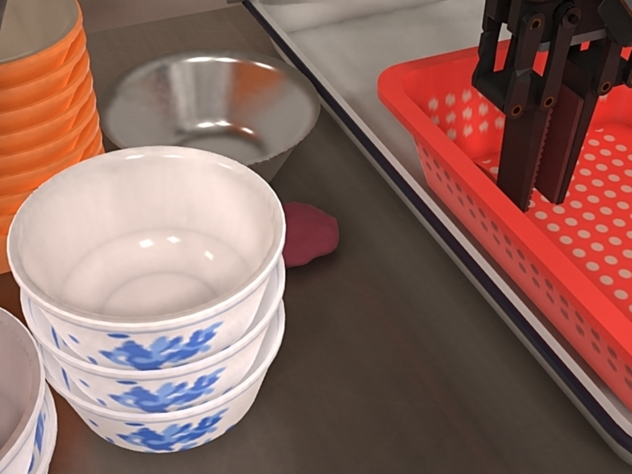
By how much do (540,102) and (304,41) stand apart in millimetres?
310

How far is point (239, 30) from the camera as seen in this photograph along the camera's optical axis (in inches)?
28.27

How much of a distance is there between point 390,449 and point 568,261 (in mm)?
123

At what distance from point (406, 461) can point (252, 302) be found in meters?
0.123

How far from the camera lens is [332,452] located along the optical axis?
412mm

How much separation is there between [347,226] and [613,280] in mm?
159

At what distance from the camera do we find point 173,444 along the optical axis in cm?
37.6

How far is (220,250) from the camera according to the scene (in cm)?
40.4

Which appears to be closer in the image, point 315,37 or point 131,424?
point 131,424

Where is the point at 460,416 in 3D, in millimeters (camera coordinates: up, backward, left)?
(-89, -429, -72)

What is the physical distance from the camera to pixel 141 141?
0.565 meters

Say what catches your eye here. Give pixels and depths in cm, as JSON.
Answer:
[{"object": "rice bowls", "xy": [162, 280], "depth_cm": 40.5}]

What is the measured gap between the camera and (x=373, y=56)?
2.243 ft

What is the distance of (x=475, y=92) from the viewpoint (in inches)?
22.06

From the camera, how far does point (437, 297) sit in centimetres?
49.2

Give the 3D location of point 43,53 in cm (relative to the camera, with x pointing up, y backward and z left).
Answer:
(8.2, -38.5, 12.1)

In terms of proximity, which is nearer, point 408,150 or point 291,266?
point 291,266

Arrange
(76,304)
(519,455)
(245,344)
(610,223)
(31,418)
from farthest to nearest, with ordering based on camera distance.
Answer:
(610,223), (519,455), (76,304), (245,344), (31,418)
